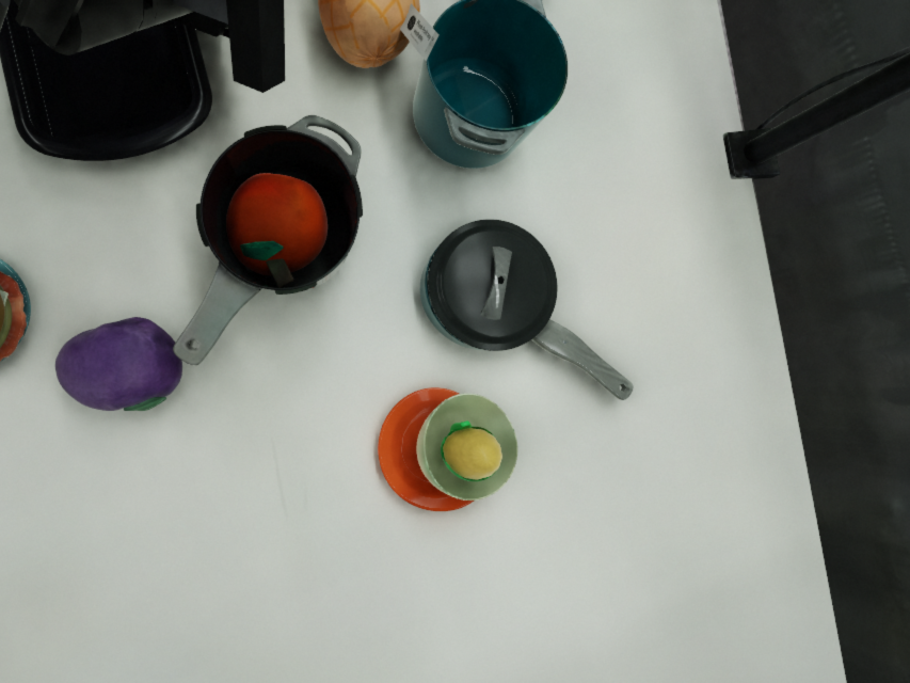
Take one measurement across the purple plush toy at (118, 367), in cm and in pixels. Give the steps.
True span ≈ 6.5 cm
Edges: (118, 321), (118, 409)
Span in pixels = 409 − 321 = 88 px
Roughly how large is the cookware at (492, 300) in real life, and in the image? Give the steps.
True span ≈ 11.3 cm
Edges: (492, 219), (492, 351)
Span in pixels = 351 − 219 = 132 px
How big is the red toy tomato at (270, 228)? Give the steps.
True span ≈ 8.0 cm
Edges: (240, 261), (312, 185)
Span in pixels = √((312 − 240)² + (261 − 185)²) = 105 px
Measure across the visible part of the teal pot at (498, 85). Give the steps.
True span ≈ 11.9 cm
Edges: (417, 84), (566, 84)
Span in pixels = 566 − 417 = 149 px
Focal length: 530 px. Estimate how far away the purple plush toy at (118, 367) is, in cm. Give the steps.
Depth = focal length × true span ÷ span in pixels = 530 × 6.5 ÷ 88 = 39.1 cm
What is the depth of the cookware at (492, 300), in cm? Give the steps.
Depth = focal length × true span ÷ span in pixels = 530 × 11.3 ÷ 132 = 45.4 cm
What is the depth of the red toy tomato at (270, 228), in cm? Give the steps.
Depth = focal length × true span ÷ span in pixels = 530 × 8.0 ÷ 105 = 40.4 cm
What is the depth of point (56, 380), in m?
0.427
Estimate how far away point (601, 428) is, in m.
0.474
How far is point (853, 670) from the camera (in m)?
1.030
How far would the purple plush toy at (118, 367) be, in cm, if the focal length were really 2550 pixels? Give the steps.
Depth = focal length × true span ÷ span in pixels = 2550 × 6.5 ÷ 88 = 188.4 cm
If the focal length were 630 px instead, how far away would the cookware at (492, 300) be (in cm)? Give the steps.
Depth = focal length × true span ÷ span in pixels = 630 × 11.3 ÷ 132 = 53.9 cm
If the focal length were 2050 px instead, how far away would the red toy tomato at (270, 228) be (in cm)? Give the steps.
Depth = focal length × true span ÷ span in pixels = 2050 × 8.0 ÷ 105 = 156.2 cm
